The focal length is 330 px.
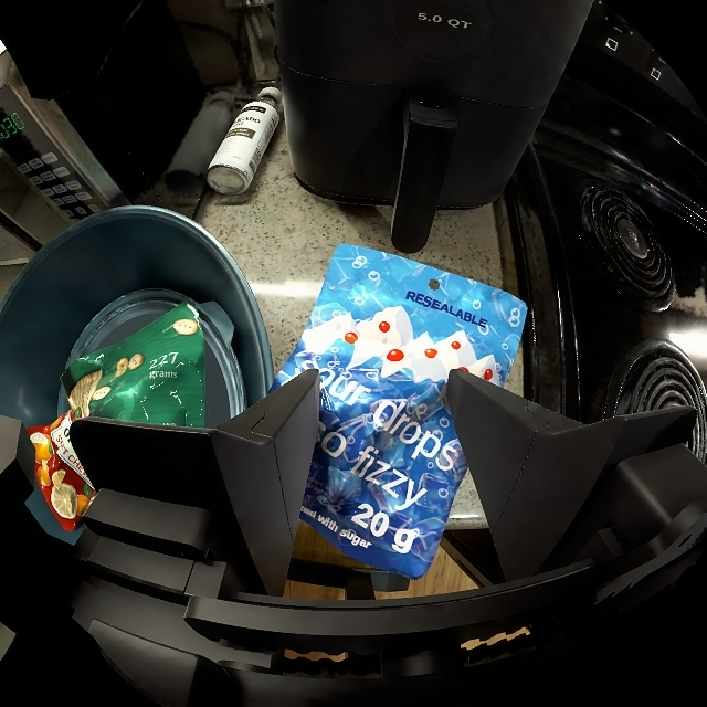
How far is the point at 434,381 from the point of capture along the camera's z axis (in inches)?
4.41

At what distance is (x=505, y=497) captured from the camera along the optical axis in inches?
2.82

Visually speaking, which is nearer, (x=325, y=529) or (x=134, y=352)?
(x=325, y=529)

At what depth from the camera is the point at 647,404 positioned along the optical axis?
221mm

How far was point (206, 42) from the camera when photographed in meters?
0.208

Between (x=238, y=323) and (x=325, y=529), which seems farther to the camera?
(x=238, y=323)

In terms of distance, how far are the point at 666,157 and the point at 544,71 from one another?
1.196ft

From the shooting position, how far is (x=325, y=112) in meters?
0.218

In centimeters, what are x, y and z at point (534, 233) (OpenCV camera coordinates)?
(18.7, -12.4, 28.9)

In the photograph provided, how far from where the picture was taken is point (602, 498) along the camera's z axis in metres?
0.043

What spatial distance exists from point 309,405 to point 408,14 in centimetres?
23.4

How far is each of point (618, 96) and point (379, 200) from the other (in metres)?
0.376

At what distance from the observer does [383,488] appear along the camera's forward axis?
0.351 feet

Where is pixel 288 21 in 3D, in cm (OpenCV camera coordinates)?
(-4.6, -23.8, 14.5)

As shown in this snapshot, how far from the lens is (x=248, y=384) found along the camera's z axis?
0.237 meters

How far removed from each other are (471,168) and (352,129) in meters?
0.115

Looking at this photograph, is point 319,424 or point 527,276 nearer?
point 319,424
